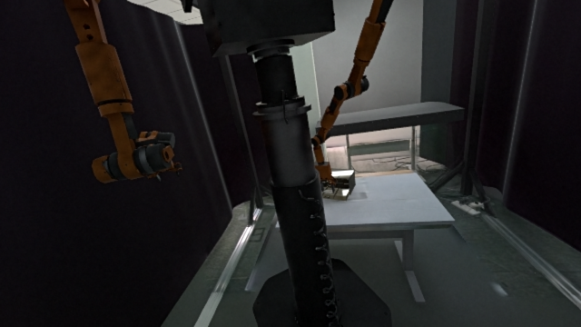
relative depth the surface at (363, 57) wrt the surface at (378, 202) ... -16.1 inches.
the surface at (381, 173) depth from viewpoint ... 60.0 inches.
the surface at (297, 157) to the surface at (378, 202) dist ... 29.4 inches.
